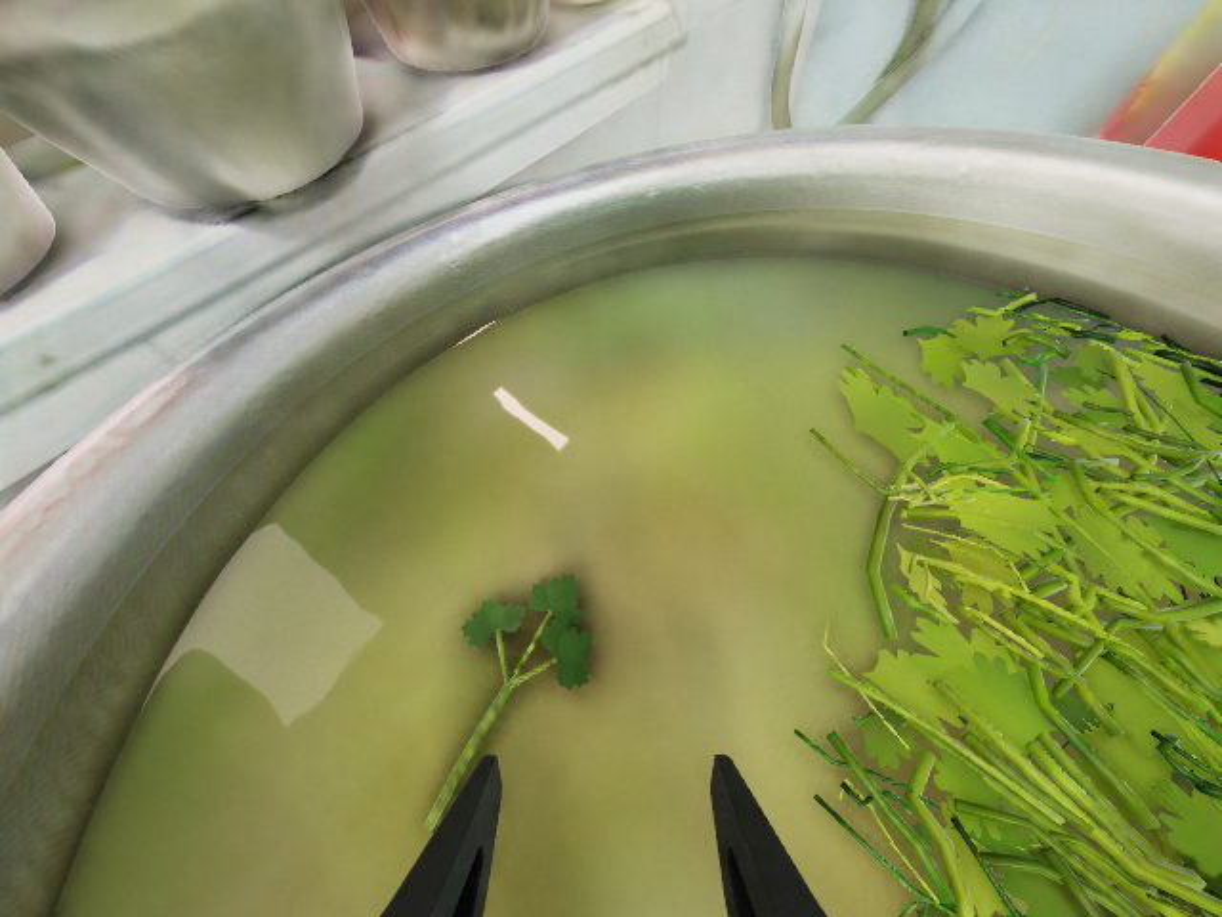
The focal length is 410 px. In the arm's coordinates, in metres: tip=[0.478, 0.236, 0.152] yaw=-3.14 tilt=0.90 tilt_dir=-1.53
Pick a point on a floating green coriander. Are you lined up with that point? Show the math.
Floating green coriander: at (1205, 409)
Going straight down, the gripper lands at: (616, 737)
Gap right in the image ≈ 0.282 m
Gap up in the image ≈ 0.133 m
Image right, in the arm's axes = (cos(yaw), sin(yaw)) = (cos(-3.14), sin(-3.14)) = (-1.000, -0.002)
Image up, in the arm's axes = (-sin(yaw), cos(yaw)) = (0.002, -1.000)
Move = gap right * image right + gap up * image up = 0.282 * (-1.000, -0.002) + 0.133 * (0.002, -1.000) = (-0.282, -0.134) m
Goal = tip + move = (0.478, 0.236) + (-0.282, -0.134) = (0.196, 0.102) m
Length of the move = sqrt((-0.282)^2 + (-0.134)^2) = 0.312 m
Lined up (within 0.02 m)? 0.312 >= 0.02, so no
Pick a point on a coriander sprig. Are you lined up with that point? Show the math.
Coriander sprig: at (485, 625)
Going straight down, the gripper lands at: (616, 737)
Gap right in the image ≈ -0.052 m
Gap up in the image ≈ 0.038 m
Image right, in the arm's axes = (cos(yaw), sin(yaw)) = (cos(-3.14), sin(-3.14)) = (-1.000, -0.002)
Image up, in the arm's axes = (-sin(yaw), cos(yaw)) = (0.002, -1.000)
Move = gap right * image right + gap up * image up = -0.052 * (-1.000, -0.002) + 0.038 * (0.002, -1.000) = (0.052, -0.038) m
Goal = tip + move = (0.478, 0.236) + (0.052, -0.038) = (0.530, 0.198) m
Length of the move = sqrt(0.052^2 + (-0.038)^2) = 0.064 m
Lined up (within 0.02 m)? 0.064 >= 0.02, so no
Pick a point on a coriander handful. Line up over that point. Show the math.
Coriander handful: at (1140, 558)
Going straight down, the gripper lands at: (616, 737)
Gap right in the image ≈ 0.212 m
Gap up in the image ≈ 0.062 m
Image right, in the arm's axes = (cos(yaw), sin(yaw)) = (cos(-3.14), sin(-3.14)) = (-1.000, -0.002)
Image up, in the arm's axes = (-sin(yaw), cos(yaw)) = (0.002, -1.000)
Move = gap right * image right + gap up * image up = 0.212 * (-1.000, -0.002) + 0.062 * (0.002, -1.000) = (-0.212, -0.062) m
Goal = tip + move = (0.478, 0.236) + (-0.212, -0.062) = (0.266, 0.174) m
Length of the move = sqrt((-0.212)^2 + (-0.062)^2) = 0.221 m
Lined up to begin with (within 0.02 m)? 0.221 >= 0.02, so no
